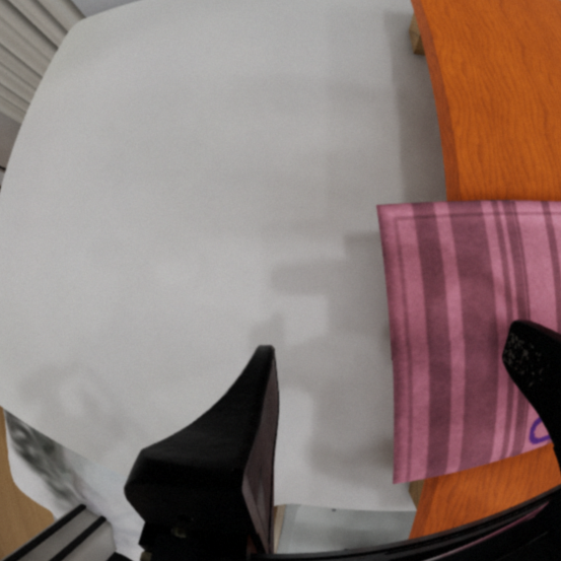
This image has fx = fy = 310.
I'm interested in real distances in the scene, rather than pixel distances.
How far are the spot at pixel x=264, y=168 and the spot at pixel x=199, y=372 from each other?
7.2 inches
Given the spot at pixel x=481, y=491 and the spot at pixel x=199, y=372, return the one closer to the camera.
It's the spot at pixel x=481, y=491.
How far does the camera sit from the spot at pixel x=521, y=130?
5.4 inches or so.
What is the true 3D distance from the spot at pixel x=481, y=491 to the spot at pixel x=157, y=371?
I'd say 10.4 inches.
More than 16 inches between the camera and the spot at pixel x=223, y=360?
no
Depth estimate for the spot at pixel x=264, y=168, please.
The depth is 10.1 inches.
